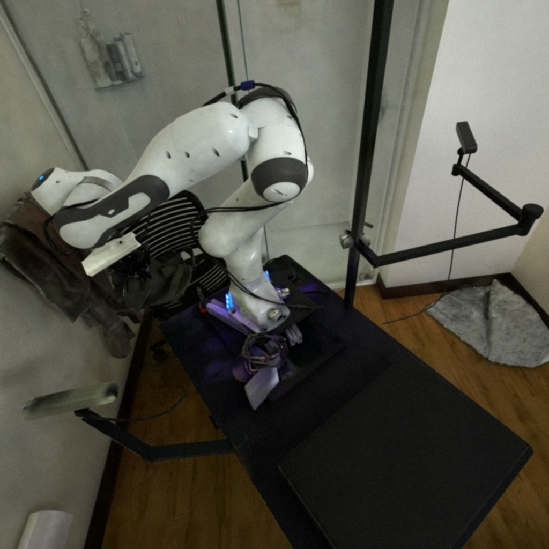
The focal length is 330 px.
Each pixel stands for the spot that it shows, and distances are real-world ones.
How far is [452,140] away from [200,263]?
4.483ft

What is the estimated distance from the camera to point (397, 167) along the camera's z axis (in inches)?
66.50

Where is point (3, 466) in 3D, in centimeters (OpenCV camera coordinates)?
(-77.5, 55.0, 94.5)

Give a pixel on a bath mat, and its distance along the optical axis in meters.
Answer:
[476,311], 2.026 meters

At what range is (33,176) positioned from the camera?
1219 mm

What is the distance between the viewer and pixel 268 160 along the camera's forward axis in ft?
1.841

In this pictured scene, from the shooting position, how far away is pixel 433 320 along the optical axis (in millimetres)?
2014

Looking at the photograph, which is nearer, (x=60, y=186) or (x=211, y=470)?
(x=60, y=186)

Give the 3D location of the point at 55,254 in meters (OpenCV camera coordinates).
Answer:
(-0.711, -0.065, 1.073)

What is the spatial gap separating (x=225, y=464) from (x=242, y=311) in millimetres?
888

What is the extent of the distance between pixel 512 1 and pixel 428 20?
0.265m

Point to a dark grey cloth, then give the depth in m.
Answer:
[169, 285], 0.969 m

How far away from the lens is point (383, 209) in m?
1.970

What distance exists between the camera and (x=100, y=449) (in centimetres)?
143.6

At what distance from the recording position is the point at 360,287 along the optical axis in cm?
225.5

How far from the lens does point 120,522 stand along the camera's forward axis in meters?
1.397

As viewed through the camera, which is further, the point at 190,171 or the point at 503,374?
the point at 503,374

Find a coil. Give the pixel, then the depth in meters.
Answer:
(252, 339), 1.022 meters

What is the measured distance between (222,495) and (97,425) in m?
0.993
